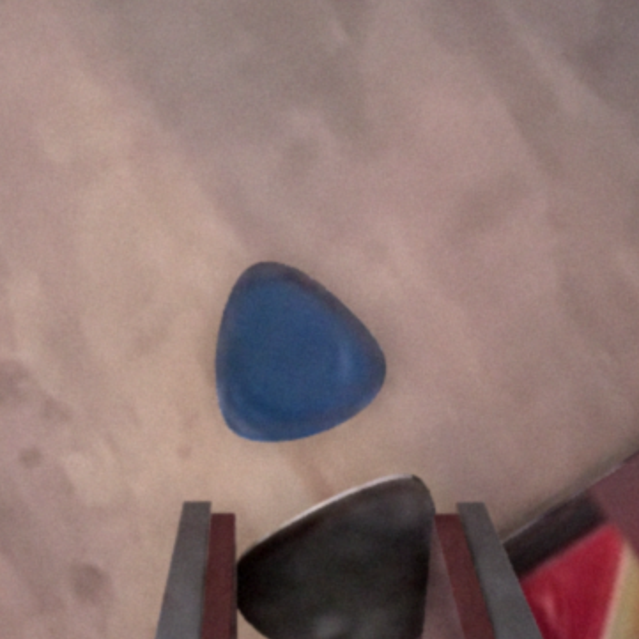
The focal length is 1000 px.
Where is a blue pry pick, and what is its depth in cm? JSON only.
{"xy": [308, 386], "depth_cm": 17.3}
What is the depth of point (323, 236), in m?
0.179
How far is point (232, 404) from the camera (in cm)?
17.2
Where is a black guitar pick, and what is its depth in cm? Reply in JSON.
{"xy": [369, 560], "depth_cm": 12.4}
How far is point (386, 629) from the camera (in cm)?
12.9
